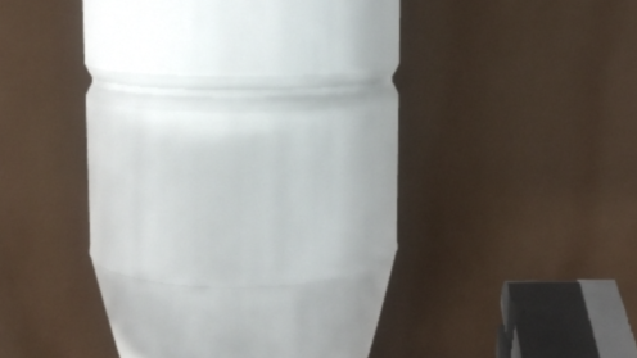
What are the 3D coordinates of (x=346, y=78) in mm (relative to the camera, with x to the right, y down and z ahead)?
(4, -15, 162)

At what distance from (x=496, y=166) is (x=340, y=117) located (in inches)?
2.17

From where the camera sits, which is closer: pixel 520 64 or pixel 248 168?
pixel 248 168

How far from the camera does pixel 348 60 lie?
6.34 inches

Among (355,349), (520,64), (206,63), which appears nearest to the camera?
(206,63)

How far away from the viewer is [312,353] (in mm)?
169

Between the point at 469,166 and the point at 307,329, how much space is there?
0.06 m

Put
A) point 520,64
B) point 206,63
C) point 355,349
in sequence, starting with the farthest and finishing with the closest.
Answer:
point 520,64
point 355,349
point 206,63

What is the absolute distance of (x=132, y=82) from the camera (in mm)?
161

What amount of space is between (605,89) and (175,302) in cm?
9.2

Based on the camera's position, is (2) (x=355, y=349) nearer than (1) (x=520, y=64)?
Yes

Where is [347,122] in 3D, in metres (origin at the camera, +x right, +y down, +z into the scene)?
(0.004, -0.008, 0.163)

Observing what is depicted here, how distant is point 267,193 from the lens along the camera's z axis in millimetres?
159

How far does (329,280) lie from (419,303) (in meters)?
0.05

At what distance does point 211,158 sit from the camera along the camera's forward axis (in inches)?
6.21

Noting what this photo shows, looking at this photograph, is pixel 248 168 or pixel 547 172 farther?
pixel 547 172

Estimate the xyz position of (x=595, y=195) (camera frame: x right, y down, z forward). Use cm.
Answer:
(5.2, 0.3, 20.8)

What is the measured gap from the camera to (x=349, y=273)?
0.549 feet

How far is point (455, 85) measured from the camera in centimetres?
20.5

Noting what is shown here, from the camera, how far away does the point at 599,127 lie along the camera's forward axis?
8.10 inches

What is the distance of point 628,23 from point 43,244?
118 mm

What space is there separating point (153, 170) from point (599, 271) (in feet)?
0.31

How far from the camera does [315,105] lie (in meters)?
0.16
